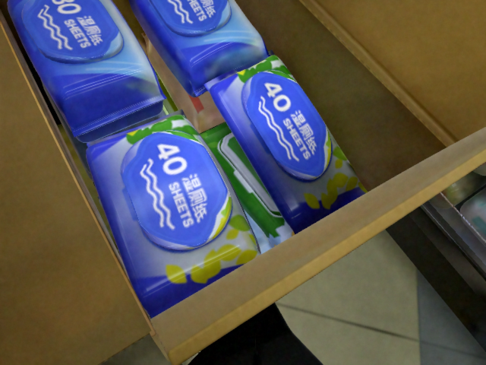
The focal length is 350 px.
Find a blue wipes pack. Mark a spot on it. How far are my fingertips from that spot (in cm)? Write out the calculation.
Where the fingertips would meet: pixel (255, 295), depth ≈ 11.2 cm
Blue wipes pack: pixel (112, 61), depth ≈ 31.4 cm
Ahead = object depth − fingertip depth = 31.4 − 11.2 = 20.2 cm
Right of the fingertips ≈ -12.1 cm
Down from the fingertips ≈ -14.5 cm
Distance = √(ahead² + right² + down²) = √(20.2² + (-12.1)² + (-14.5)²) = 27.7 cm
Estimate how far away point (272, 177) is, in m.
0.323
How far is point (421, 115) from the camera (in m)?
0.283
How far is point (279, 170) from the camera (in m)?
0.326
